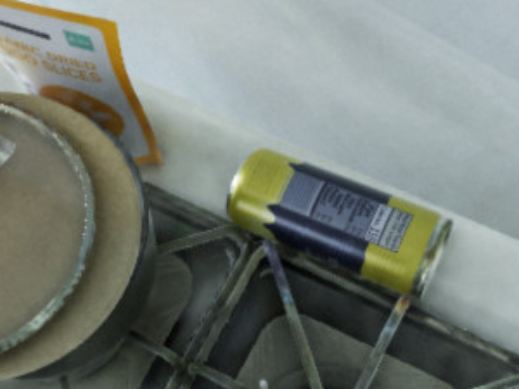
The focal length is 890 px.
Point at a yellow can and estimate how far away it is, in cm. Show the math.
Pixel: (256, 201)
Endpoints: (232, 178), (439, 260)
Apparent span = sqrt((439 - 232)^2 + (260 - 178)^2) = 223 px
Physical span: about 14.4 cm
Depth = focal length * physical span / apparent span = 890 * 14.4 / 223 = 57.5 cm
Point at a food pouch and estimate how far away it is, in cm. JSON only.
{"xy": [94, 71], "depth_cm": 55.3}
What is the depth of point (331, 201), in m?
0.577
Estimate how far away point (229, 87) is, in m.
0.768
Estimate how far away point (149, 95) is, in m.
0.678
